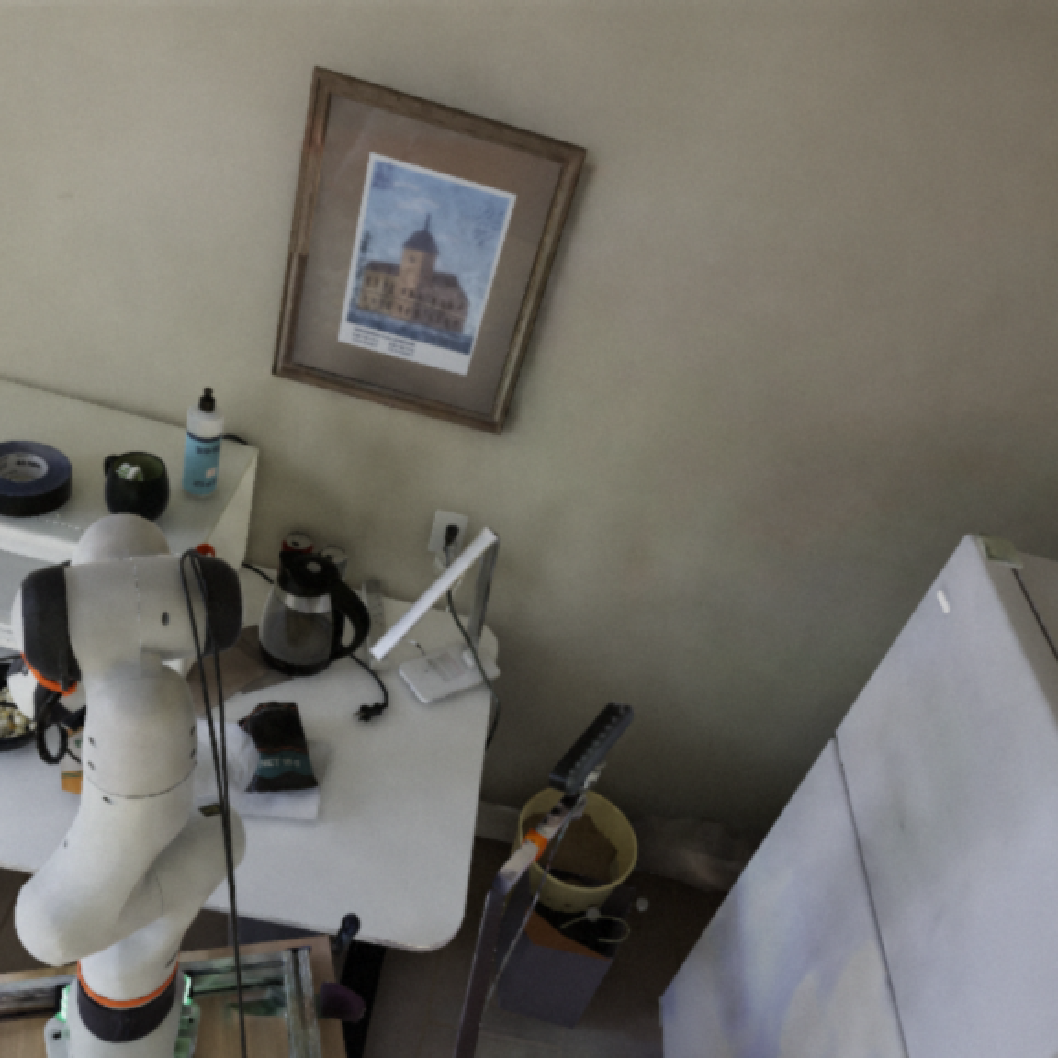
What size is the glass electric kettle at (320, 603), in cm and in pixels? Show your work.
True size ≈ 23.1 cm
Endpoints: (301, 673), (333, 562)
Apparent size = √((333 - 301)² + (673 - 562)²) = 116 px
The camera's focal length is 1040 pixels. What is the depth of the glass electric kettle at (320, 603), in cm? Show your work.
Depth = focal length × true size / apparent size = 1040 × 23.1 / 116 = 207.1 cm
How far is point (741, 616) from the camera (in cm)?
227.8
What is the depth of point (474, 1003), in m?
1.183
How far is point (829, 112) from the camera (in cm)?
164.3
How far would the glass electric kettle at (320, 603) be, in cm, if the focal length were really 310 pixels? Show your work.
Depth = focal length × true size / apparent size = 310 × 23.1 / 116 = 61.7 cm
